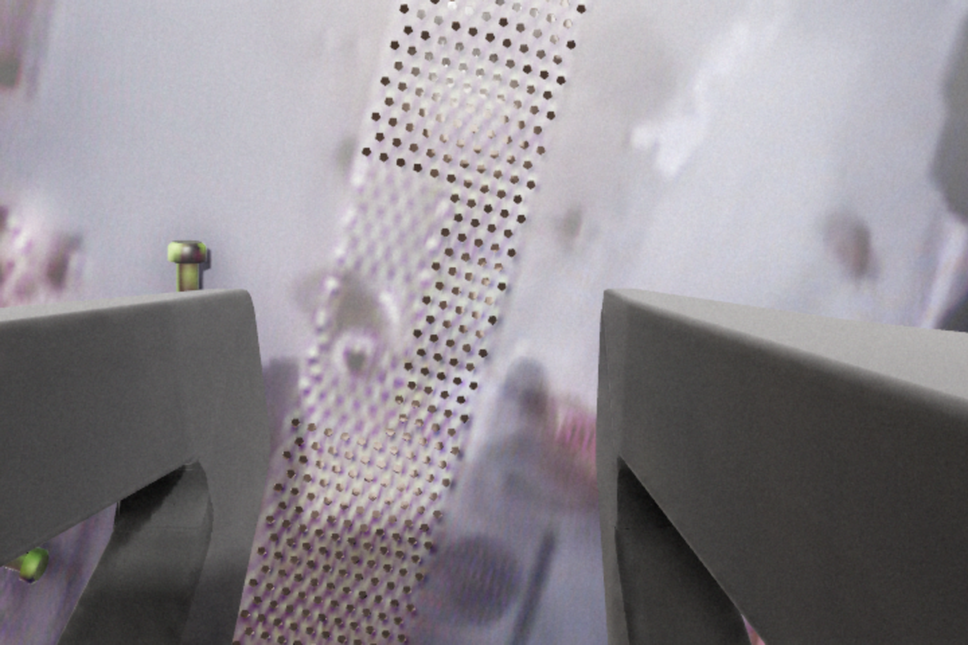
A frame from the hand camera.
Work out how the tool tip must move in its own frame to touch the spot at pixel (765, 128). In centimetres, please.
right by 3.6 cm / up by 0.6 cm / forward by 4.9 cm
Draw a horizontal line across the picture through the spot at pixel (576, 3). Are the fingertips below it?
yes
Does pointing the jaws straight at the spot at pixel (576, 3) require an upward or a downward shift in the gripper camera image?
up
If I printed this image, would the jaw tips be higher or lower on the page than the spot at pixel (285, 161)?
lower
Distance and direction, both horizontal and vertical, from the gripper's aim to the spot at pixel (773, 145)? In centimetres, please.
right by 3.7 cm / up by 0.4 cm
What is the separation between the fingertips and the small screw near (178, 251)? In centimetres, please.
4.8 cm
